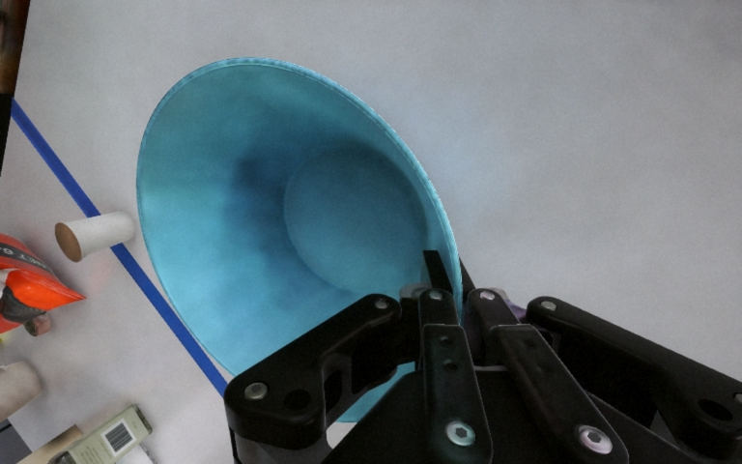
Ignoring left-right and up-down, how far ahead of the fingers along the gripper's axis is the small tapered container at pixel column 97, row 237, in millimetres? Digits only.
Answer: 119
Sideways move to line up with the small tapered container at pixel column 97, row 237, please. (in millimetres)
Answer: left by 255
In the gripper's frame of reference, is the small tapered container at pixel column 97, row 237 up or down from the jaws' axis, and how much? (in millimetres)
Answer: down by 35
